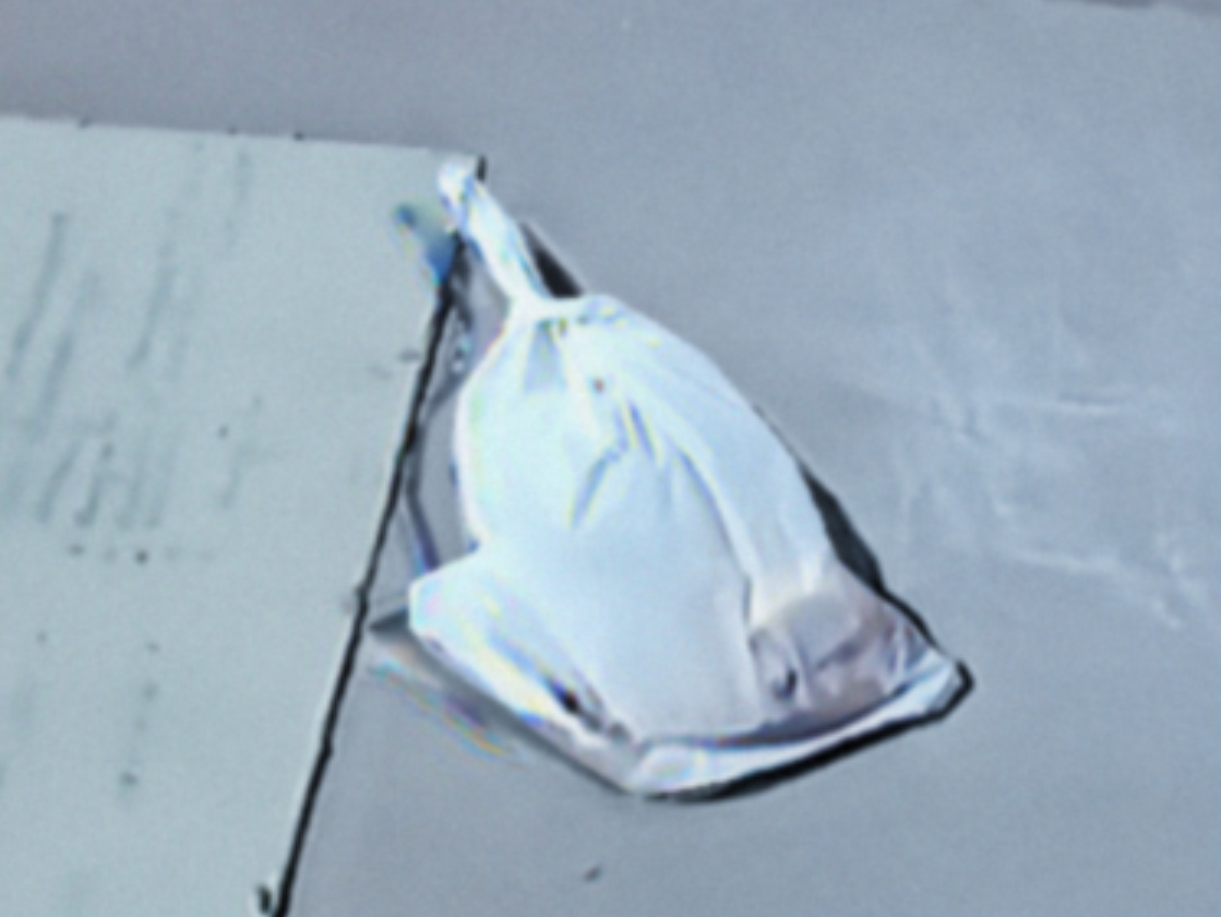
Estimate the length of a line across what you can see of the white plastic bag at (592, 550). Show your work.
Real span ≈ 10.5 cm
Edge pixels: (482, 690), (726, 382)
Span in the image = √((726 − 482)² + (690 − 382)²) = 393 px
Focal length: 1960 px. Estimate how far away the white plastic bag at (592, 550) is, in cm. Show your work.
Depth = focal length × real span / span in the image = 1960 × 10.5 / 393 = 52.4 cm
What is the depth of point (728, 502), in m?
0.522
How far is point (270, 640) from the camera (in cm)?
53.4
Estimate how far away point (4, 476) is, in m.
0.558
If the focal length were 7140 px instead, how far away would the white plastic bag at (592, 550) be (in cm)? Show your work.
Depth = focal length × real span / span in the image = 7140 × 10.5 / 393 = 190.8 cm
